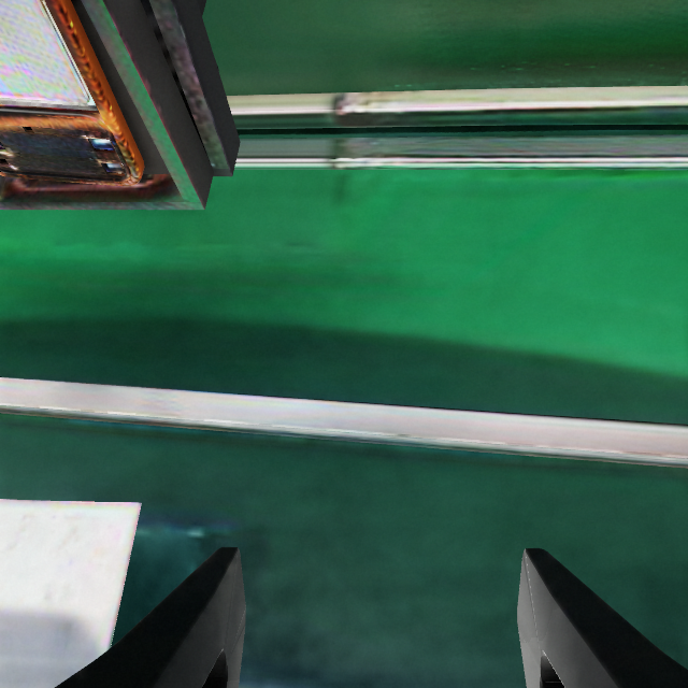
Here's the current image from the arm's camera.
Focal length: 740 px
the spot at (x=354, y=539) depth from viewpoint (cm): 53.6
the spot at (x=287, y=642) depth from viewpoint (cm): 51.5
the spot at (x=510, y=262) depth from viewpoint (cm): 60.3
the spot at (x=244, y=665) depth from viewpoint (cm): 51.4
